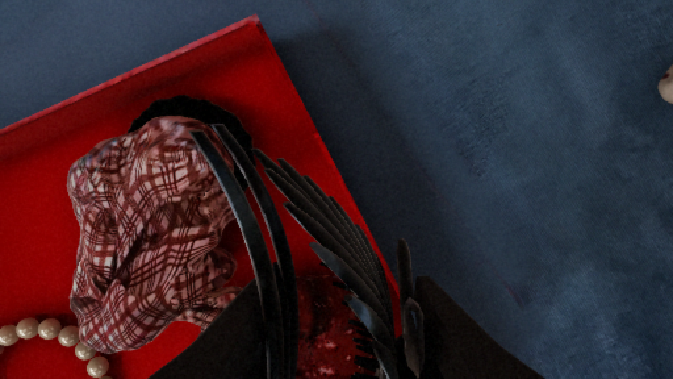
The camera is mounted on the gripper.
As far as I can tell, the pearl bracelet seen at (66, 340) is 0.216 m from the camera.
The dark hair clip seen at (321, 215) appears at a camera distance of 0.098 m.
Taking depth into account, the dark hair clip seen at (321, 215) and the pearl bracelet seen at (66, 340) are 0.179 m apart.
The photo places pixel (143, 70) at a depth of 0.188 m.
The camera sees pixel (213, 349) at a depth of 0.075 m.
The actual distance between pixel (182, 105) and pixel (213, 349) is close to 0.157 m.
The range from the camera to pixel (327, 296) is 0.205 m.
